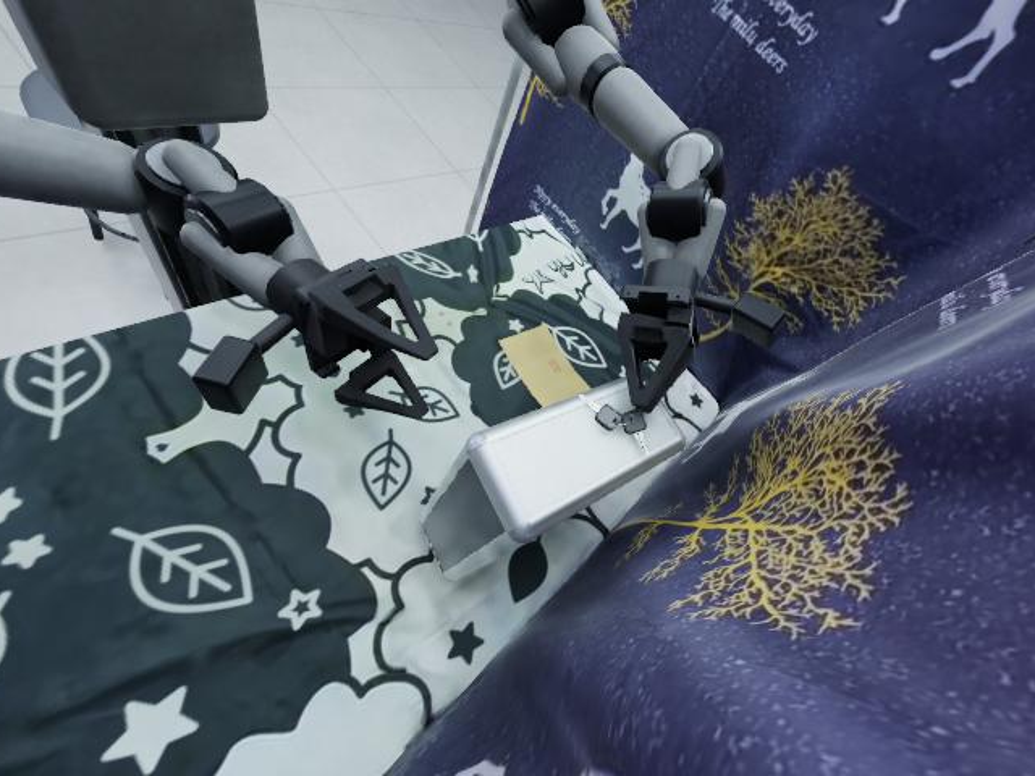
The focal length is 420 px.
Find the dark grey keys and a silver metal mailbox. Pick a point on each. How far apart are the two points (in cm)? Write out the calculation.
Dark grey keys: pixel (610, 425), depth ≈ 38.7 cm
Silver metal mailbox: pixel (513, 456), depth ≈ 34.0 cm
Gap in the image plane ≈ 8.5 cm
Depth gap = 38.7 − 34.0 = 4.7 cm
Straight-line distance = √(gap in the image plane² + depth gap²) = √(8.5² + 4.7²) = 9.7 cm
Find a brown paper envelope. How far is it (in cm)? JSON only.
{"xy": [549, 383], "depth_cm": 74.6}
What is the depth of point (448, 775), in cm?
34.0
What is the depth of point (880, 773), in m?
0.12
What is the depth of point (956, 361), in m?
0.27
